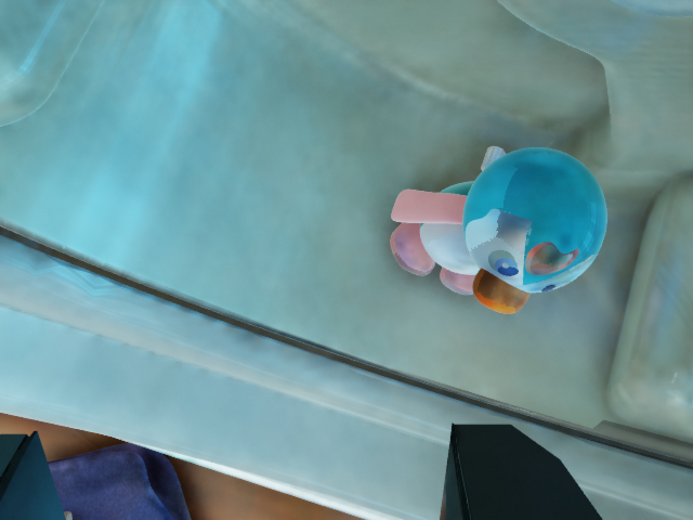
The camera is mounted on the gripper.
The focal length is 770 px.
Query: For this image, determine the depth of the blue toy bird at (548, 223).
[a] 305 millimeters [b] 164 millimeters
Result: b
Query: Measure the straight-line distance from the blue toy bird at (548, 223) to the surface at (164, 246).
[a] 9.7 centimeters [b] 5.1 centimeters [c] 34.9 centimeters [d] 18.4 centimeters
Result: a
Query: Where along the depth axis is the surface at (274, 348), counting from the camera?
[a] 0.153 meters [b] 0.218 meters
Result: b
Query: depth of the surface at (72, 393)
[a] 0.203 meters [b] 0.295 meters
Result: a
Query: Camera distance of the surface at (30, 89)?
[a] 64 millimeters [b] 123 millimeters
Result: b
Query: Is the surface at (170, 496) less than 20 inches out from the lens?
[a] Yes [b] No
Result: a
